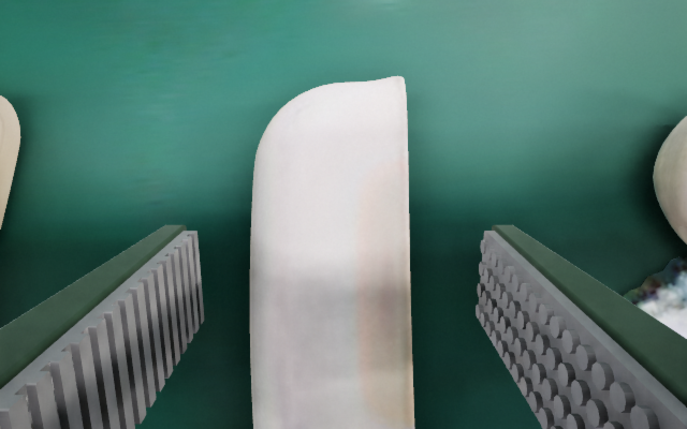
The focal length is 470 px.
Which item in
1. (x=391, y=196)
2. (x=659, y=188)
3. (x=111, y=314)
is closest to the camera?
(x=111, y=314)

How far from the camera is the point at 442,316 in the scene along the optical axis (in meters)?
0.140

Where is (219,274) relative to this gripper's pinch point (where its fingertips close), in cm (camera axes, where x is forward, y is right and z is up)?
(2.8, -3.6, -0.5)

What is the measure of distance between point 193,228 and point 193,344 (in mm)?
34

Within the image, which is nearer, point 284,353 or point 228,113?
point 284,353

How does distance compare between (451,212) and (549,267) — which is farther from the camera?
(451,212)

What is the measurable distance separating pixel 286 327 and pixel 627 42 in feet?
0.443

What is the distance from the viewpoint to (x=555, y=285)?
0.075 metres

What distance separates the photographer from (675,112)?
5.74 inches

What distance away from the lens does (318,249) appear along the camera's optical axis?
0.108 m

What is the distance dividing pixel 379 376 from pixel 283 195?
46 millimetres

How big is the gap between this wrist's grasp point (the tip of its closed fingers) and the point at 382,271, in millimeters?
12

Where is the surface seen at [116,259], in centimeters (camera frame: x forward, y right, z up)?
(8.5, -4.0, -0.8)

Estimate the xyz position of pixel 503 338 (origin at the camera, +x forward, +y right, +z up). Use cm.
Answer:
(9.3, 3.2, -2.4)

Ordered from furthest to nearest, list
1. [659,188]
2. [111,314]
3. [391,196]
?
1. [659,188]
2. [391,196]
3. [111,314]

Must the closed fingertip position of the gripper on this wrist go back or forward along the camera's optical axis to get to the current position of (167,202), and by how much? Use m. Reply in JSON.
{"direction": "forward", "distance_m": 0.030}

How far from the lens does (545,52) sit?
148 mm

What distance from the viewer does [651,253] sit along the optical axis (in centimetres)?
14.2

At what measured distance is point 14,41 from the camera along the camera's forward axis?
0.486 ft

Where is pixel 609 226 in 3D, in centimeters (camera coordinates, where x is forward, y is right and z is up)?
(14.2, 8.0, -0.4)

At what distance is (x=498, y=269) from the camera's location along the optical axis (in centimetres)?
9.3

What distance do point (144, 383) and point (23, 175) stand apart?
0.327 ft

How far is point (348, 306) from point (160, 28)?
10.7 cm

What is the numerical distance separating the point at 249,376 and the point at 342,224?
0.061 meters

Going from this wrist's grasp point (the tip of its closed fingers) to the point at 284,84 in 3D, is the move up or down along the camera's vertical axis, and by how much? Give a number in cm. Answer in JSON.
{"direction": "up", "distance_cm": 5.3}

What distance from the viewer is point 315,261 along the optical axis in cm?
10.7

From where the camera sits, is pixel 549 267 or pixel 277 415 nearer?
pixel 549 267
